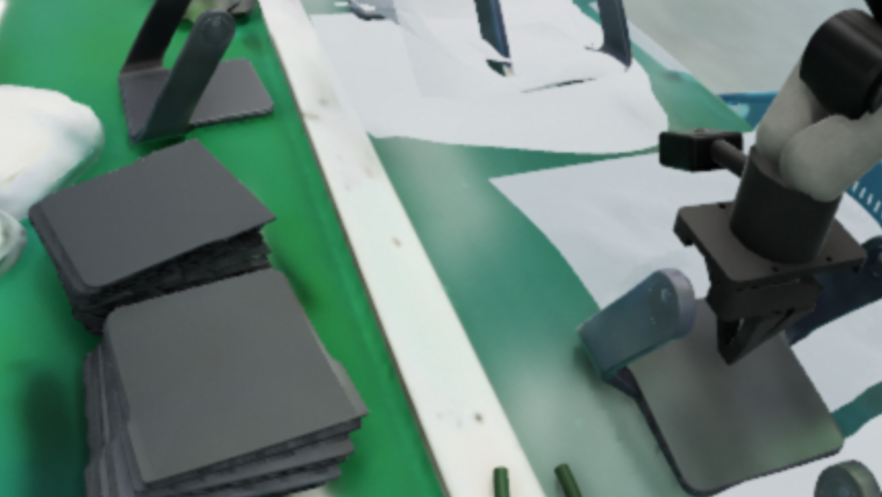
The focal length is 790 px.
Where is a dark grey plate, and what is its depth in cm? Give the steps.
Location: (174, 353)
Opposite edges: (126, 398), (322, 342)
Span in pixels = √((322 - 126)² + (398 - 342)²) = 204 px
Real span ≈ 12.6 cm
Distance = focal length · real span / span in pixels = 790 · 12.6 / 204 = 48.8 cm
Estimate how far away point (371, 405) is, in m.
0.494
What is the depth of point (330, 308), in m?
0.563
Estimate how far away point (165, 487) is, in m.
0.404
